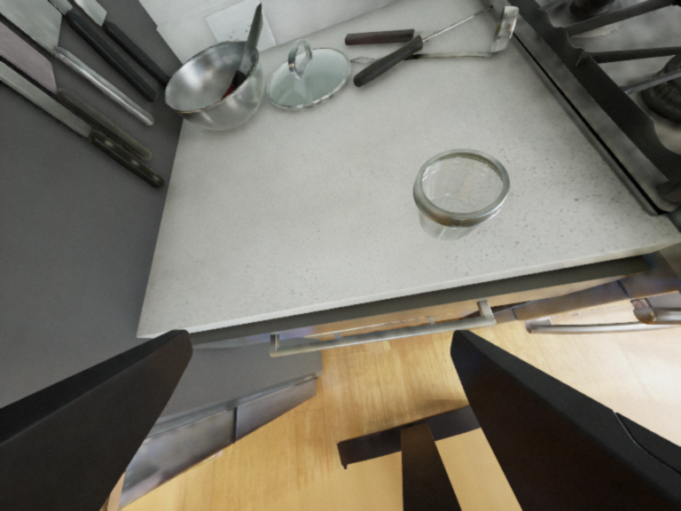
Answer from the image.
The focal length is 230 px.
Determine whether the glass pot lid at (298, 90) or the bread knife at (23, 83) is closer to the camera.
The bread knife.
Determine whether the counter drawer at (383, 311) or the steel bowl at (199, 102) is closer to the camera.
The counter drawer.
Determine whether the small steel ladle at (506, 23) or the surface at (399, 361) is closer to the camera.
The small steel ladle at (506, 23).
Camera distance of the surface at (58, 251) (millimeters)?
Around 270 mm.
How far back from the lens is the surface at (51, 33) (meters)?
Around 0.300 m.
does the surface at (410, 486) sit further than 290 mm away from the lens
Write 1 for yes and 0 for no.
1
